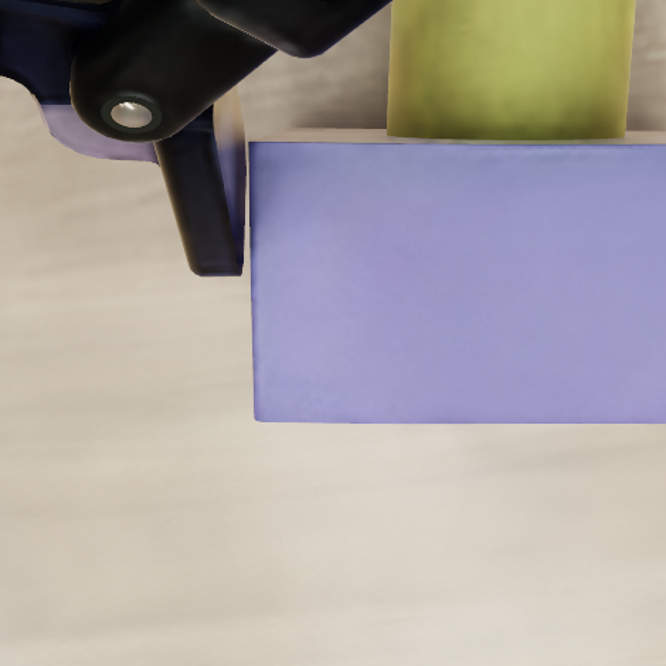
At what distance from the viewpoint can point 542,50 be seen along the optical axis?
162 millimetres

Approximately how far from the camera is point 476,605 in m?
0.236

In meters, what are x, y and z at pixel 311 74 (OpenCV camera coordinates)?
(-0.004, -0.049, 0.216)

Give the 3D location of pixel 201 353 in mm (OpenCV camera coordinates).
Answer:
(-27, 4, 226)

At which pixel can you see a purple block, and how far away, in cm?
[352, 289], 14.6 cm

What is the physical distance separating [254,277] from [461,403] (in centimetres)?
3.2

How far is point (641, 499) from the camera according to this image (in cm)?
23.1

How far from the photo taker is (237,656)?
23.9cm

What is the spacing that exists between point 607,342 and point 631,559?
10.2 centimetres

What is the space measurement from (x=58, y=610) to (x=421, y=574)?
0.079 m

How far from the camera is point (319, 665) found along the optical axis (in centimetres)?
23.9

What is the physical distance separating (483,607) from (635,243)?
116 millimetres

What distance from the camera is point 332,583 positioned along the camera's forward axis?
0.235 m

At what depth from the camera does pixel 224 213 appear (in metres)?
0.134

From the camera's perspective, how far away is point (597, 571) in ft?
0.767
